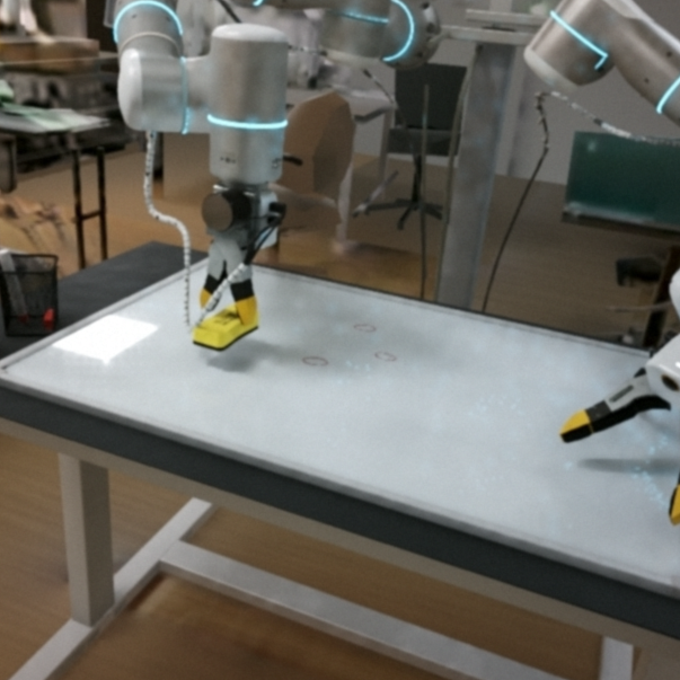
Seen from the camera, of the black mesh pen holder seen at <34, 323> and point <426, 552> the further one is the black mesh pen holder seen at <34, 323>.
Seen from the camera, of point <253, 160> and point <452, 228> the further one is point <452, 228>.
Seen from the camera, of point <606, 456> and point <65, 289> the further one is point <65, 289>.
Point <138, 69> is at a depth of 101.3 cm.
The depth of point <547, 399> is 107.1 cm.
The Euclidean distance from the black mesh pen holder seen at <34, 323> to point <138, 69> measures 40.1 cm.
